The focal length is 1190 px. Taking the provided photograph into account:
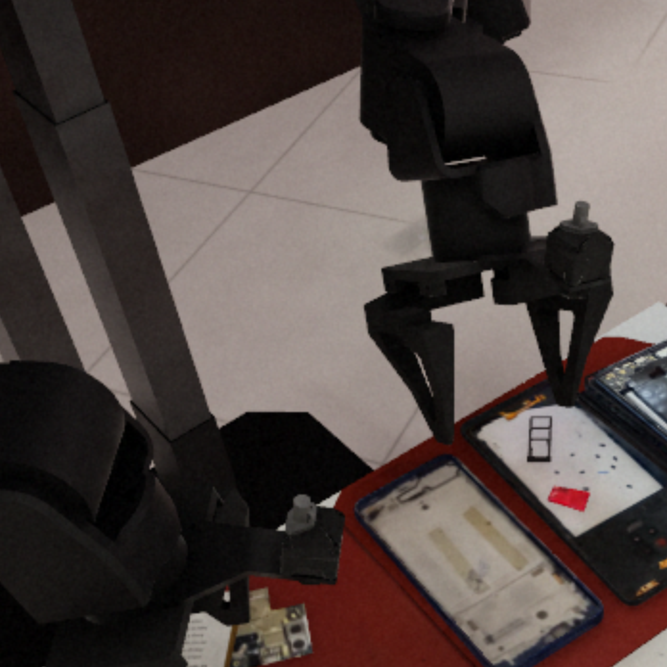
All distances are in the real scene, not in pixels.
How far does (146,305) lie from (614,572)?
51.1 centimetres

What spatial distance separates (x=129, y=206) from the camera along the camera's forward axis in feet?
3.228

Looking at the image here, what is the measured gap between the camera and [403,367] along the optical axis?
26.77 inches

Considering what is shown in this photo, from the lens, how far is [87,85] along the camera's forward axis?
91.8 cm

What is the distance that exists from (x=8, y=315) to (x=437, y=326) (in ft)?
1.485

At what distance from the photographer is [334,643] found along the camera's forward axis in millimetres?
674

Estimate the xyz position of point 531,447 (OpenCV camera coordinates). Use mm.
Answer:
(128, 74, 759)

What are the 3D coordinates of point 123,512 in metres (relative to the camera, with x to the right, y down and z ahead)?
(-0.089, 0.076, 0.508)

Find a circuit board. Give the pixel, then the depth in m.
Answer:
(276, 631), 0.684 m

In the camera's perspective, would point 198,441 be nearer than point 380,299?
No

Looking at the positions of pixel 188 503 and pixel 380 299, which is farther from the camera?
pixel 380 299

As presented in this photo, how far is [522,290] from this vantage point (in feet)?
2.143

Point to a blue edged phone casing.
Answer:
(437, 545)

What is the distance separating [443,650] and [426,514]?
0.323 ft

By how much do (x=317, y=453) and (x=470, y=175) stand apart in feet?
3.176

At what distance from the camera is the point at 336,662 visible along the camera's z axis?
0.664 metres

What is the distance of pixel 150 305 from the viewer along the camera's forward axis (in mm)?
1041

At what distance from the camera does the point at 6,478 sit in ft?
1.546

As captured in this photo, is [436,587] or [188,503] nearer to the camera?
[188,503]
